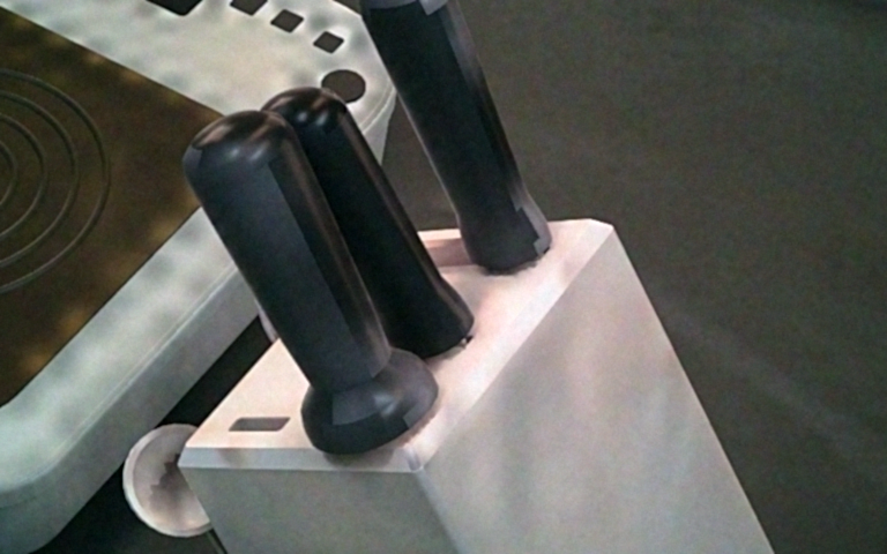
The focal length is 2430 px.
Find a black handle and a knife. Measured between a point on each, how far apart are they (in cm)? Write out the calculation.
Black handle: at (247, 177), depth ≈ 39.3 cm
Knife: at (431, 51), depth ≈ 42.4 cm
Difference across the image ≈ 3.8 cm
Depth difference = 42.4 − 39.3 = 3.1 cm
Total distance = √(difference across the image² + depth difference²) = √(3.8² + 3.1²) = 4.9 cm
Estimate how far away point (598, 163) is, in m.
0.656
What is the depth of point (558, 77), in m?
0.678
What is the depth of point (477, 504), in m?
0.423
